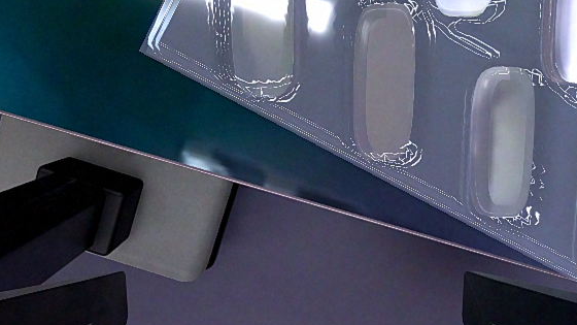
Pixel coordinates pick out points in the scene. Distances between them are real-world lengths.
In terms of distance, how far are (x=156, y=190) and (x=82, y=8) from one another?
0.634m

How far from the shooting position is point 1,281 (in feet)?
1.642

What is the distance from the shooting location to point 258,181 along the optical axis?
0.198 meters

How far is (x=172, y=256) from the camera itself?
32.08 inches

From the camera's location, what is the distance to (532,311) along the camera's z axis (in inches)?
2.84

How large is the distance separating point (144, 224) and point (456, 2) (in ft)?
2.503

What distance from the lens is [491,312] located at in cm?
8.7

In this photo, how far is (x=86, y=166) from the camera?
75.5 centimetres

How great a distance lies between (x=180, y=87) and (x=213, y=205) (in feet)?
2.039

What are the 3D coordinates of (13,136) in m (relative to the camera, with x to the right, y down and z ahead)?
(-0.527, -0.057, 0.781)

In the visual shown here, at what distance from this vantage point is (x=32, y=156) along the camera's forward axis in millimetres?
787

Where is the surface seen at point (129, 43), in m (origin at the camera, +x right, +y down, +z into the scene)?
(-0.076, -0.059, 0.187)

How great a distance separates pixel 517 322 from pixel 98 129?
190 millimetres

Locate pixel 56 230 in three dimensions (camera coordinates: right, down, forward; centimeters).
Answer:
(-32.4, 9.0, 58.0)

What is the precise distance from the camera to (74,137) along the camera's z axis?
0.774 metres

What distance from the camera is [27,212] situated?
581 millimetres

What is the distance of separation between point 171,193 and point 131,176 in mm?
82

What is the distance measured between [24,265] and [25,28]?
44.9 centimetres
